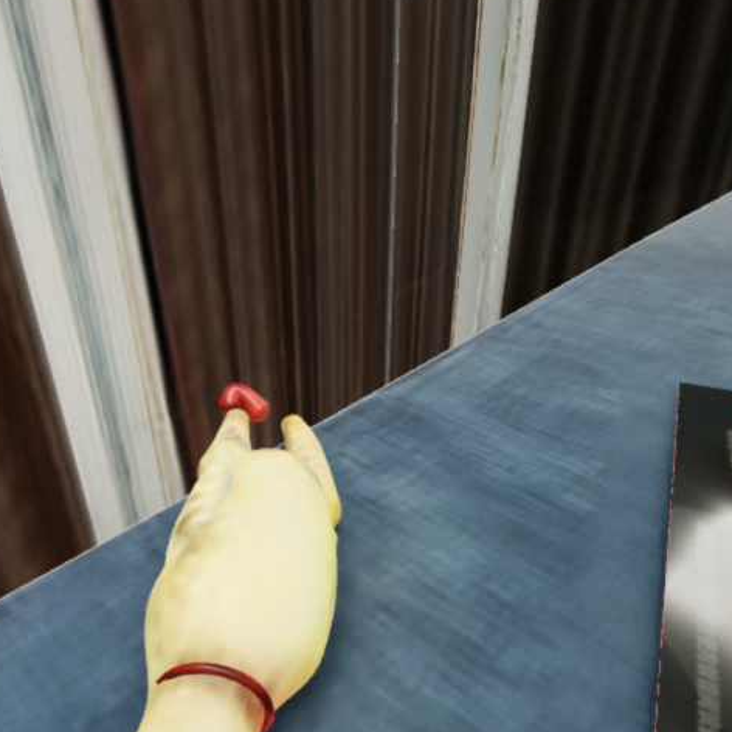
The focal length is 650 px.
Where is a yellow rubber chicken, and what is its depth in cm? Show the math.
Position in the image: (253, 625)
Edge pixels: (144, 637), (306, 681)
Span in the image = √((306 - 144)² + (681 - 637)²) = 168 px
Physical span ≈ 2.9 cm
Depth = focal length · physical span / span in the image = 650 · 2.9 / 168 = 11.2 cm
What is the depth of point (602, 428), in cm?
19.1
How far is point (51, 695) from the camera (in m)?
0.13
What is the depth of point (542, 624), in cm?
13.4
